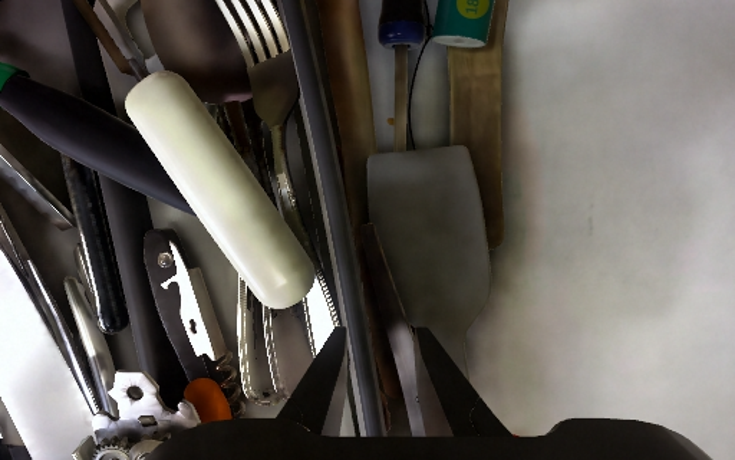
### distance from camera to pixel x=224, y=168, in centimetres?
The distance between the lens and pixel x=224, y=168 is 16.7 centimetres.

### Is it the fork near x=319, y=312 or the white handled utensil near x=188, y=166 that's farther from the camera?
Between the fork near x=319, y=312 and the white handled utensil near x=188, y=166, the greater distance from the camera belongs to the fork.

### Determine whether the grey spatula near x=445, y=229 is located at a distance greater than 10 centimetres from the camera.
Yes

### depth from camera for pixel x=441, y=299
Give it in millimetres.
From the lens, pixel x=441, y=299 is about 195 millimetres away.

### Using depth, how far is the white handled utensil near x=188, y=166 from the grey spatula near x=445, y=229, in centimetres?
The 3D distance between the white handled utensil near x=188, y=166 and the grey spatula near x=445, y=229 comes to 11.5 centimetres.

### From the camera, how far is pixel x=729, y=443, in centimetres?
From where the picture was taken, pixel x=729, y=443 is about 21.0 centimetres away.

